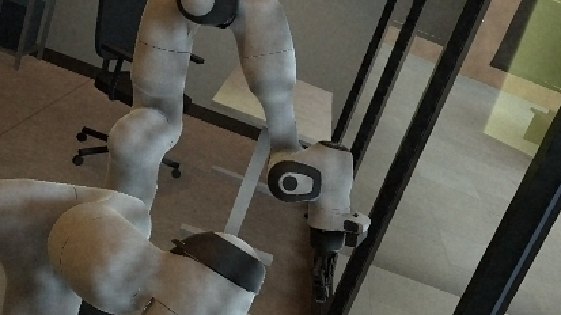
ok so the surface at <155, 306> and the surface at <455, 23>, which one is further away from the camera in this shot the surface at <455, 23>
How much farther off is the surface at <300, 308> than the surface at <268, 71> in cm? About 203 cm.
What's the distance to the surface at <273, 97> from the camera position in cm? 149 cm, roughly.
